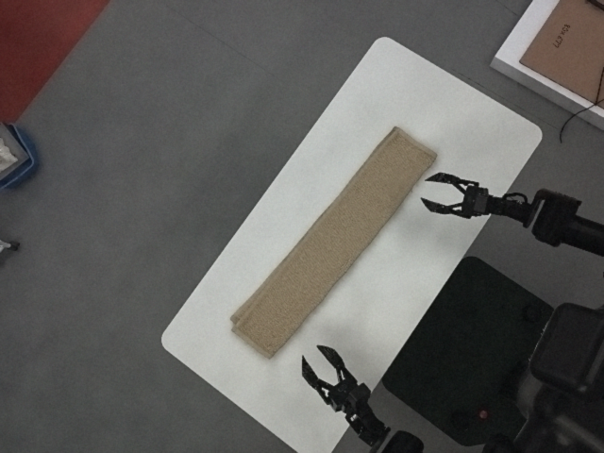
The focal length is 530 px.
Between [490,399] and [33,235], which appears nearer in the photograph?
[490,399]

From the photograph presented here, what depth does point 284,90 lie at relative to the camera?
256.6cm

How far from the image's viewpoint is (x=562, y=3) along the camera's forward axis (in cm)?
239.3

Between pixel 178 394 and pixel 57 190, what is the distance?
3.767 ft

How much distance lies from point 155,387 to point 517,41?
2240 mm

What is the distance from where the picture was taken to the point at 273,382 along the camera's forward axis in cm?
155.5

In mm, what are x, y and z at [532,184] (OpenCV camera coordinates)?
(1023, -186, 2369)

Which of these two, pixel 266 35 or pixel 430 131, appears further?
pixel 266 35

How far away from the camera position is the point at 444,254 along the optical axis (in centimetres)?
157.8

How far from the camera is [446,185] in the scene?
161.4 centimetres

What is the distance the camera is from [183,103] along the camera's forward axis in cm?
260.8

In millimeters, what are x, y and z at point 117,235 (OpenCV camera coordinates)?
(-871, 42, 2521)

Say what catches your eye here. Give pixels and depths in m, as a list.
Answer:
- brown towel (333,247): 1.601 m
- white box (518,35): 2.397 m
- blue bin (33,153): 2.599 m

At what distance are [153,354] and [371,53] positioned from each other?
1598 mm

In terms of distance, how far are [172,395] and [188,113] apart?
1.318 m

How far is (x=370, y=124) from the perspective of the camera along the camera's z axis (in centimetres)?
166.9

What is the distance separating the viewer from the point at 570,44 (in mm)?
2356

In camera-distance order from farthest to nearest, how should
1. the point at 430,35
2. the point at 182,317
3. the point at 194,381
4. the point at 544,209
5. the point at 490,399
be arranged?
the point at 430,35, the point at 194,381, the point at 490,399, the point at 182,317, the point at 544,209
